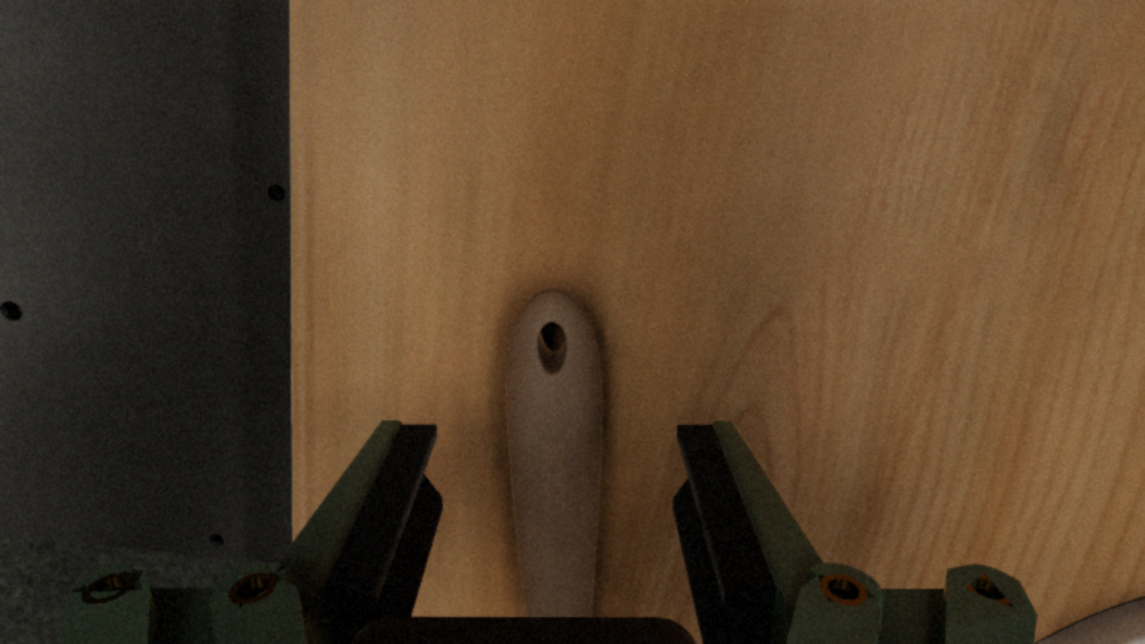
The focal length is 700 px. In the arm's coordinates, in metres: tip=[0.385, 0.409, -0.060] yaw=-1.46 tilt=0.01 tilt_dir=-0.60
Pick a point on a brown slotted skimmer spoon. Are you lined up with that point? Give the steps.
Brown slotted skimmer spoon: pixel (567, 541)
Spot straight below the gripper: (558, 425)
Gap right in the picture ≈ 0.002 m
Gap up in the picture ≈ -0.034 m
Picture right, in the arm's axes = (cos(yaw), sin(yaw)) = (cos(-1.46), sin(-1.46)) = (0.111, -0.994)
Picture up, in the arm's axes = (-sin(yaw), cos(yaw)) = (0.994, 0.111)
Move = gap right × picture right + gap up × picture up = 0.002 × (0.111, -0.994) + (-0.034) × (0.994, 0.111) = (-0.034, -0.006) m
Target = tip + move = (0.385, 0.409) + (-0.034, -0.006) = (0.351, 0.403) m
Distance to move = √((-0.034)² + (-0.006)²) = 0.035 m
Lined up (within 0.02 m)? 0.035 ≥ 0.02, so no
